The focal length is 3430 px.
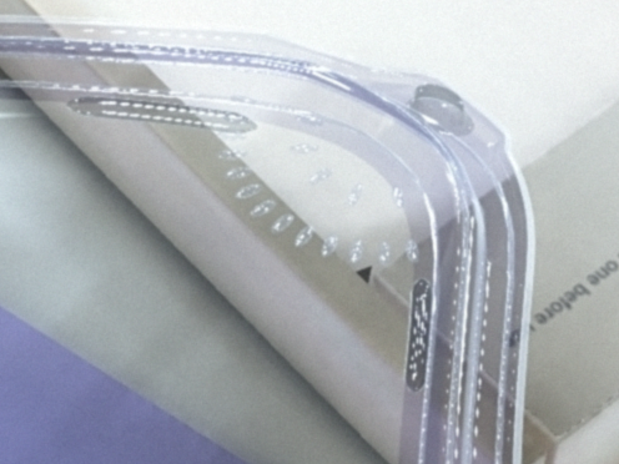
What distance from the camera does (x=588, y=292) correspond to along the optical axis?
1.489 feet

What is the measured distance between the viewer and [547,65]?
50.8cm

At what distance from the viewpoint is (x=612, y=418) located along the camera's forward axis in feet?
1.471

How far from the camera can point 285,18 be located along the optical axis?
0.514 m

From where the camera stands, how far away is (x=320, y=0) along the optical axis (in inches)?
20.30

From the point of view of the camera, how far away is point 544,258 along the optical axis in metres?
0.457

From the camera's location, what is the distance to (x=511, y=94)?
1.656 ft

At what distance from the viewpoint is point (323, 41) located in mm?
511

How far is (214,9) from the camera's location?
1.690ft
